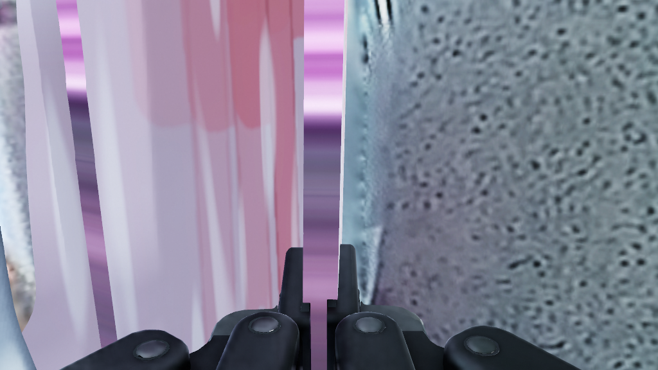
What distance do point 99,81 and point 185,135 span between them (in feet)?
0.098

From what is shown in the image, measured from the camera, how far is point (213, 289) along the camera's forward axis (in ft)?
0.528

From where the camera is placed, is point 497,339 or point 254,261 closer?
point 497,339

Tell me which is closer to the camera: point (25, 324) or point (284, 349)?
point (284, 349)

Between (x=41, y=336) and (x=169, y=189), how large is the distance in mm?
47

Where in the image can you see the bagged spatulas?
(320, 155)

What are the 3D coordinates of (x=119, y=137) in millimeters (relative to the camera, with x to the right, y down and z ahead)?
(-48, -11, 121)

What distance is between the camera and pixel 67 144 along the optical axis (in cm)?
12.9

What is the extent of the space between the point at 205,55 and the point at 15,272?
7.1 cm

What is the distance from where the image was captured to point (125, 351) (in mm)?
87

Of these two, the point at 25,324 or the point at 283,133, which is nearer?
the point at 25,324

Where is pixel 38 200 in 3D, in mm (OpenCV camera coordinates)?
(-69, 4, 125)

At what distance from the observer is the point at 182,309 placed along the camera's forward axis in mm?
149

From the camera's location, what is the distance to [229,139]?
0.157 meters

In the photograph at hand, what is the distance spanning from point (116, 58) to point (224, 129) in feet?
0.139

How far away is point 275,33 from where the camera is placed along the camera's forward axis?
0.170 metres

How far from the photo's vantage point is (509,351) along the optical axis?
86 millimetres

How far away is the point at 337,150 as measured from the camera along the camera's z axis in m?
0.099
